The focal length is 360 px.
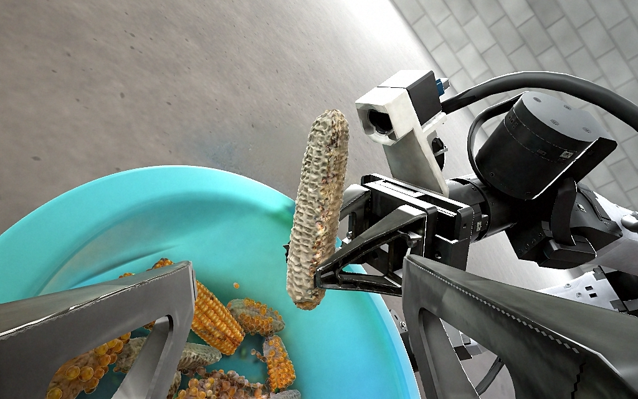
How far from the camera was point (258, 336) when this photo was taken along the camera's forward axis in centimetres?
45.5

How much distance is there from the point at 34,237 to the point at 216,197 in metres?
0.146

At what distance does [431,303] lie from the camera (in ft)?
0.271

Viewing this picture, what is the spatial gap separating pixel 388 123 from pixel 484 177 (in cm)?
9.5

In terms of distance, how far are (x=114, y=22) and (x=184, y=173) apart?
407mm

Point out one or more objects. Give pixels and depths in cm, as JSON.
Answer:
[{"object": "long grey bare cob", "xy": [311, 231], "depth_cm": 21.3}, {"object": "patchy corn cob", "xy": [273, 323], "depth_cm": 44.2}]

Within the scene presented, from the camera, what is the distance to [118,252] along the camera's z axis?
12.43 inches

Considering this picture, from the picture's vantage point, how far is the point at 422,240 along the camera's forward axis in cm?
23.1

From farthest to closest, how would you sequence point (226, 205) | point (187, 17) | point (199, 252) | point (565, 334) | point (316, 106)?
1. point (316, 106)
2. point (187, 17)
3. point (199, 252)
4. point (226, 205)
5. point (565, 334)

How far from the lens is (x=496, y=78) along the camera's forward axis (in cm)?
22.6

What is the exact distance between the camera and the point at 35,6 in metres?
0.471

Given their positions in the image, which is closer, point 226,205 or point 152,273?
point 152,273

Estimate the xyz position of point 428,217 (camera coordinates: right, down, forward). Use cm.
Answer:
(7.0, 1.1, 22.9)

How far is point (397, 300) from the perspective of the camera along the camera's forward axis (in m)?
0.777

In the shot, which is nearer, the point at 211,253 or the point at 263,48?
the point at 211,253

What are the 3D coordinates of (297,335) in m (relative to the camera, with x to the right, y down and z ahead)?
(-0.028, 0.175, 0.464)

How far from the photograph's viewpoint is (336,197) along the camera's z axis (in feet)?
0.692

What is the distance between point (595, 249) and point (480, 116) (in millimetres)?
164
